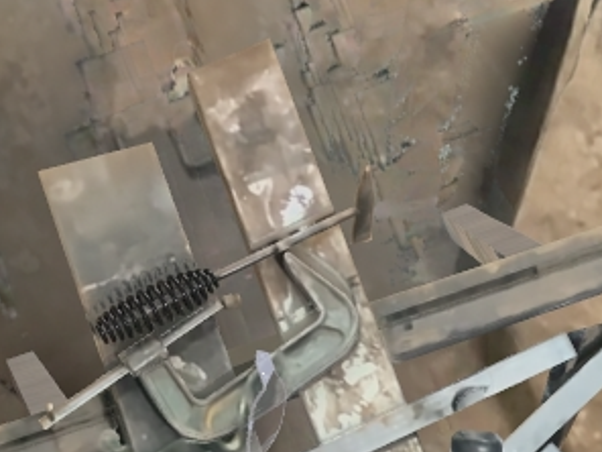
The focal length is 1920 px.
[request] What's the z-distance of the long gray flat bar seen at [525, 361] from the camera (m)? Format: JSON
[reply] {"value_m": 1.53}
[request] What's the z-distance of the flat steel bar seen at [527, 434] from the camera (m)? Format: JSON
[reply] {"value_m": 1.51}
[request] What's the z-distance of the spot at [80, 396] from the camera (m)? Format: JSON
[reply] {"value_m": 1.50}
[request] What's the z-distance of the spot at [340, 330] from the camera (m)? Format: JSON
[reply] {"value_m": 1.52}
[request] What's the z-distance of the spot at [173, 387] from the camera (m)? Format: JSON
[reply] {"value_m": 1.50}
